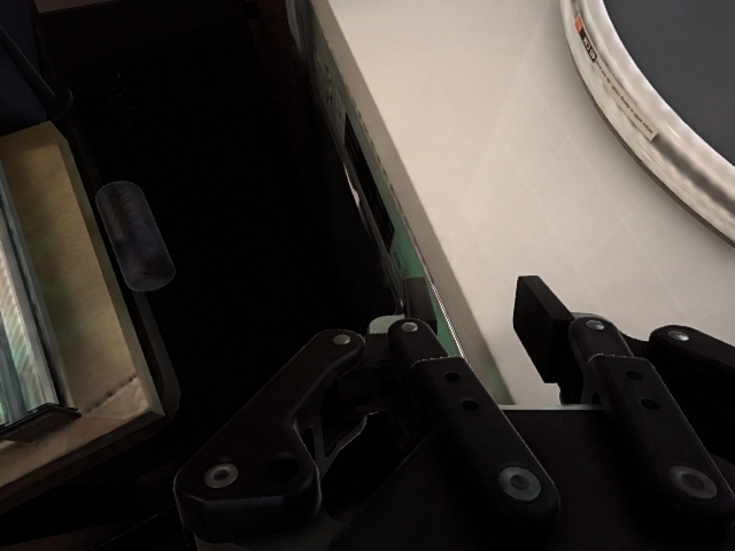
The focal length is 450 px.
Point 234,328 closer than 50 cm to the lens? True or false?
false

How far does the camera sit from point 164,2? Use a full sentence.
From the viewpoint of this photo, point 164,2 is 159.4 cm away.

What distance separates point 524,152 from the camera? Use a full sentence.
The distance from the camera to point 524,152 is 26.9 cm.

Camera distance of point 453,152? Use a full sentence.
Along the camera's viewing axis, point 453,152 is 26.8 cm out.

